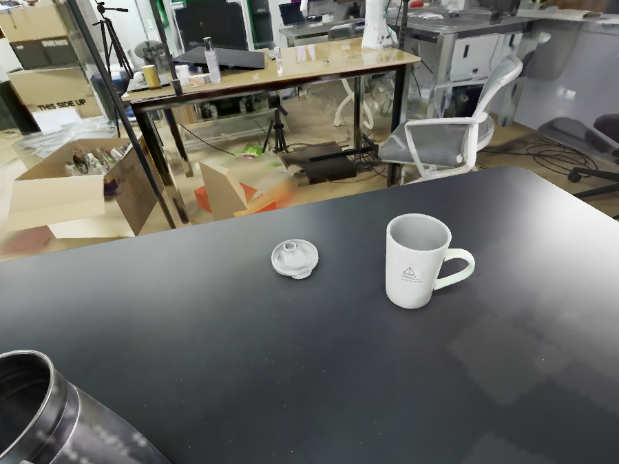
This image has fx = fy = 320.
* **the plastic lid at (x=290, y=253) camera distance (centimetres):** 59.9
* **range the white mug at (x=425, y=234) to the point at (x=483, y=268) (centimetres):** 14.9
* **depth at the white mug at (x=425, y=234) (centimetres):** 48.8
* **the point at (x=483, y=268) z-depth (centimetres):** 55.3
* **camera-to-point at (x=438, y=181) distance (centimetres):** 78.2
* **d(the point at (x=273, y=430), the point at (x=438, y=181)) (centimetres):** 64.7
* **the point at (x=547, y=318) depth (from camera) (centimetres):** 46.9
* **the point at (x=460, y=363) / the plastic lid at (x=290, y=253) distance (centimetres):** 32.0
